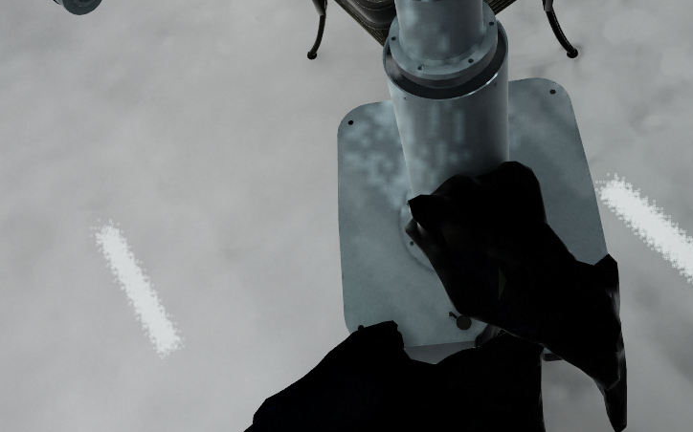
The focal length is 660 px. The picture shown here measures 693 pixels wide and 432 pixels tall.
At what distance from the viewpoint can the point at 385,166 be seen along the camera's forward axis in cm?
138.3

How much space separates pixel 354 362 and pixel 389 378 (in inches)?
2.63

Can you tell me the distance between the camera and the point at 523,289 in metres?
0.88

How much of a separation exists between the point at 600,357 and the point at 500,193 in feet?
0.86

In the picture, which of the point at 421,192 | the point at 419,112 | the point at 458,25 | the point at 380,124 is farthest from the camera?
the point at 380,124

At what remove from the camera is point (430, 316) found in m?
1.22

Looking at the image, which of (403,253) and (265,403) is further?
(403,253)

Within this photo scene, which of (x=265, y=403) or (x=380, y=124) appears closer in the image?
(x=265, y=403)

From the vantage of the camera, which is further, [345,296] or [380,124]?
[380,124]

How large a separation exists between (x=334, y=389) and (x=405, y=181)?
0.45 meters

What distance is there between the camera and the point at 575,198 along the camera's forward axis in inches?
49.72

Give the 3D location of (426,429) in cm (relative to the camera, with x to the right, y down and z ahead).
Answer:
(13.4, 35.9, 110.3)

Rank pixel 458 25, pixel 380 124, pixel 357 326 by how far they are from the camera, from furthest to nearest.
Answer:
pixel 380 124 → pixel 357 326 → pixel 458 25

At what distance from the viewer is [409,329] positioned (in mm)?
1217

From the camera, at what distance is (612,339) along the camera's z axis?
830 mm

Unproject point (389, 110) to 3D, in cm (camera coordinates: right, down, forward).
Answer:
(9.3, -23.2, 144.5)

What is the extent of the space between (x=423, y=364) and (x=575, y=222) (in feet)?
1.30

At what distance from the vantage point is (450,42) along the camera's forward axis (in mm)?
769

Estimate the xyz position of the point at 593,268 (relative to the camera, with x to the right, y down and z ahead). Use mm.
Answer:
(338, 71, 898)

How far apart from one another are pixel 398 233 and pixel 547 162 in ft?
1.08

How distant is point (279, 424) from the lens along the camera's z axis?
115.9 centimetres

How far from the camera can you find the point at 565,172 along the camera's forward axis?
50.84 inches

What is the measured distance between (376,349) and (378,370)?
3.7 centimetres
